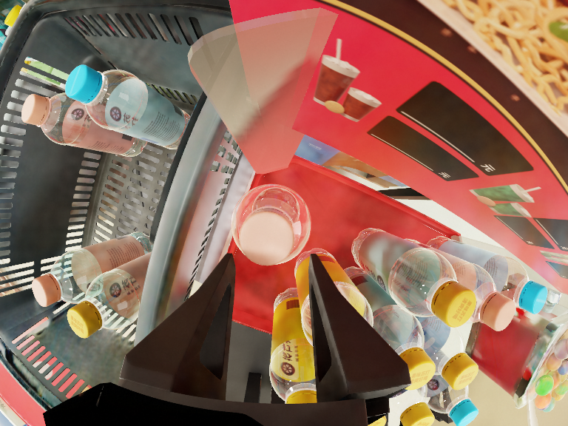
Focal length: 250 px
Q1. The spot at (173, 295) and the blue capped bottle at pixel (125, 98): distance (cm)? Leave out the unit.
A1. 19.0

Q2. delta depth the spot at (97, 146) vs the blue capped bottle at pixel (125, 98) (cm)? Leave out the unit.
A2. 7.1

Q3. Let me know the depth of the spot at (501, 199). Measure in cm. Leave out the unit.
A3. 7.5

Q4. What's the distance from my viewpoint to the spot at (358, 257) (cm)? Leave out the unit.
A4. 30.2

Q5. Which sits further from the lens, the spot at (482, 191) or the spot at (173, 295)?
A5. spot at (173, 295)

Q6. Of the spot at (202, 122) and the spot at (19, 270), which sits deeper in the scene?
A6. spot at (19, 270)

